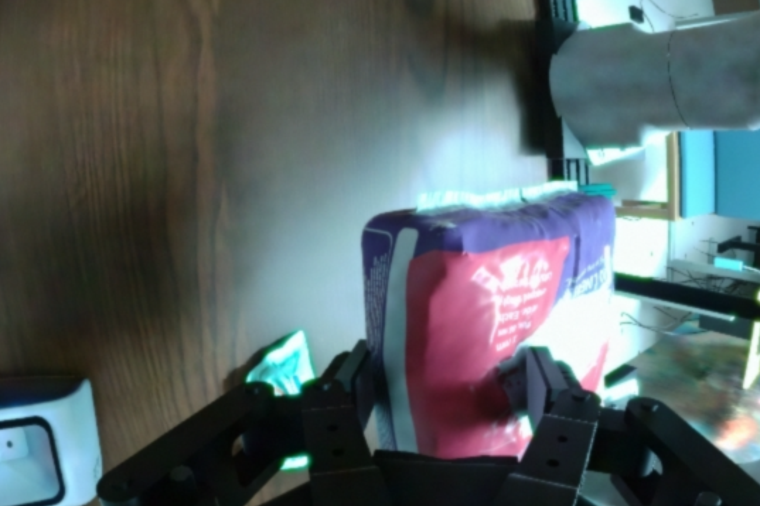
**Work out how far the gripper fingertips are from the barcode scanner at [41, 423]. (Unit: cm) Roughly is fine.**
28 cm

